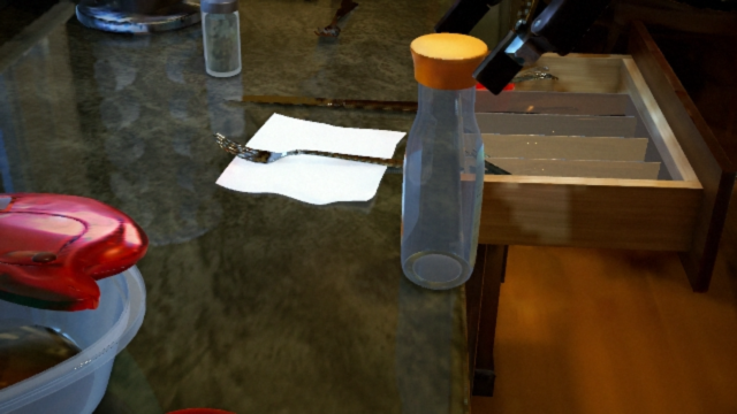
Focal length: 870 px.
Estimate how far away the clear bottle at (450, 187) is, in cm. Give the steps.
True span ≈ 5.7 cm
Opposite edges: (403, 184), (482, 189)
Span in pixels = √((482 − 403)² + (189 − 184)²) = 79 px
Distance from the camera = focal length × true span ÷ span in pixels = 870 × 5.7 ÷ 79 = 62.8 cm
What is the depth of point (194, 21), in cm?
118.0
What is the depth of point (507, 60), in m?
0.548
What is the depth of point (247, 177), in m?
0.806
